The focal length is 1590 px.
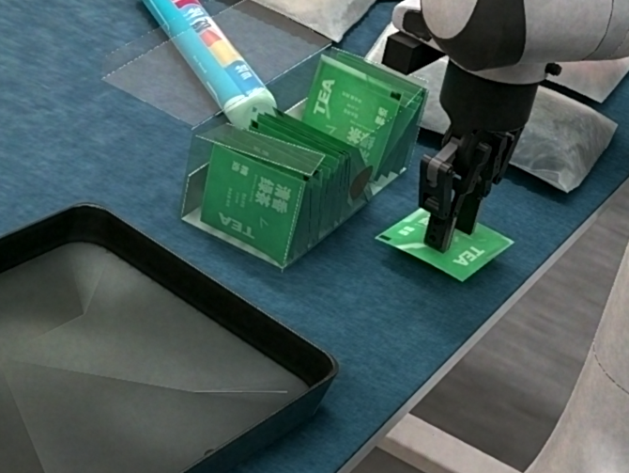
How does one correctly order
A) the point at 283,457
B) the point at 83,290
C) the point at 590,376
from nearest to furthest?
the point at 590,376 → the point at 283,457 → the point at 83,290

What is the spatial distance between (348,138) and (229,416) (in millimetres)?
398

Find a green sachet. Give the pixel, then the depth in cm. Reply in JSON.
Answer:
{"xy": [413, 230], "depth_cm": 136.3}

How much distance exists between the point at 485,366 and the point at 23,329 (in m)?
1.437

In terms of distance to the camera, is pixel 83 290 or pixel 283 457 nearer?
pixel 283 457

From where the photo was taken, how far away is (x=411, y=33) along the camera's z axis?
1267mm

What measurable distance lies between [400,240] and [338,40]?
0.390 metres

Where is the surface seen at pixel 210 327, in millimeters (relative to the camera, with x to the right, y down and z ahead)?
(-79, 69, 1209)

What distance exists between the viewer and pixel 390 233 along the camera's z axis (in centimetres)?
135.6

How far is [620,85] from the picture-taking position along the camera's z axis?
1.753 m

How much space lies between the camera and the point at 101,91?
4.941ft

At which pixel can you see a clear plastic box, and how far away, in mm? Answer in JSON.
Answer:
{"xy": [245, 214], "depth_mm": 1301}

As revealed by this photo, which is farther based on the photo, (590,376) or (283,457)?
(283,457)

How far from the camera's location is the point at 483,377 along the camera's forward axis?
2.488m

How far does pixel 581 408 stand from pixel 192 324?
1.032 ft

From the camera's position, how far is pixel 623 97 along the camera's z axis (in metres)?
1.727

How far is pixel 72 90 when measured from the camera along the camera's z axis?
58.91 inches

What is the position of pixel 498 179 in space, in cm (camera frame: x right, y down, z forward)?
(15.7, -4.9, 135.9)

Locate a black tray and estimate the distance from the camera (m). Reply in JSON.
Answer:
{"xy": [114, 353], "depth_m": 1.170}

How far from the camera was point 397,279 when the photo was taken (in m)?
1.333
